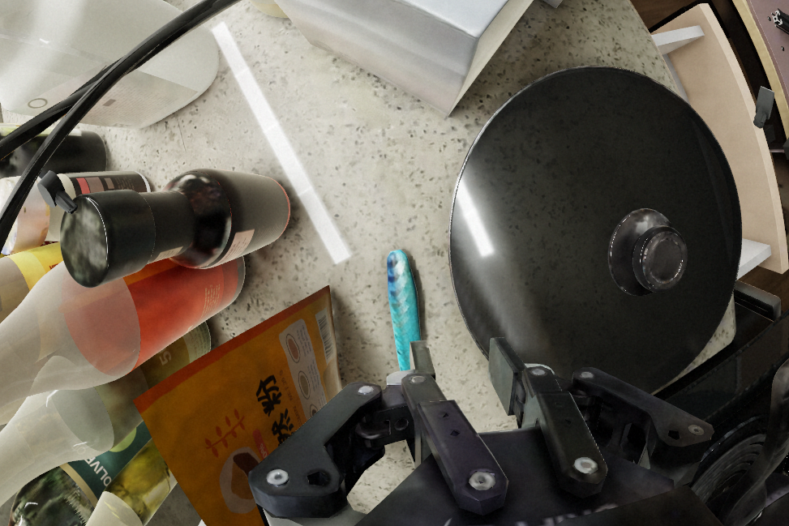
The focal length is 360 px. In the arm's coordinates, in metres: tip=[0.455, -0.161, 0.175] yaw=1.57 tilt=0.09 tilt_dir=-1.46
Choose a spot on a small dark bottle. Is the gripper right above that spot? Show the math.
Small dark bottle: pixel (259, 209)
Going straight down, the gripper lands at: (446, 307)
Gap right in the image ≈ -0.102 m
Gap up in the image ≈ 0.075 m
Image right, in the arm's axes = (cos(yaw), sin(yaw)) = (cos(1.57), sin(1.57)) = (0.001, 1.000)
Image up, in the arm's axes = (-sin(yaw), cos(yaw)) = (-1.000, 0.001)
Move = gap right · image right + gap up · image up = -0.102 · (0.001, 1.000) + 0.075 · (-1.000, 0.001) = (-0.075, -0.102) m
Goal = tip + move = (0.455, -0.161) + (-0.075, -0.102) = (0.380, -0.263) m
Length of the move = √((-0.075)² + (-0.102)²) = 0.127 m
Lined up (within 0.02 m)? 0.127 ≥ 0.02, so no
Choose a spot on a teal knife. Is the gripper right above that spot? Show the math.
Teal knife: pixel (399, 305)
Going straight down, the gripper lands at: (446, 307)
Gap right in the image ≈ -0.031 m
Gap up in the image ≈ 0.007 m
Image right, in the arm's axes = (cos(yaw), sin(yaw)) = (cos(1.57), sin(1.57)) = (0.001, 1.000)
Image up, in the arm's axes = (-sin(yaw), cos(yaw)) = (-1.000, 0.001)
Move = gap right · image right + gap up · image up = -0.031 · (0.001, 1.000) + 0.007 · (-1.000, 0.001) = (-0.007, -0.031) m
Goal = tip + move = (0.455, -0.161) + (-0.007, -0.031) = (0.448, -0.192) m
Length of the move = √((-0.007)² + (-0.031)²) = 0.032 m
Lined up (within 0.02 m)? 0.032 ≥ 0.02, so no
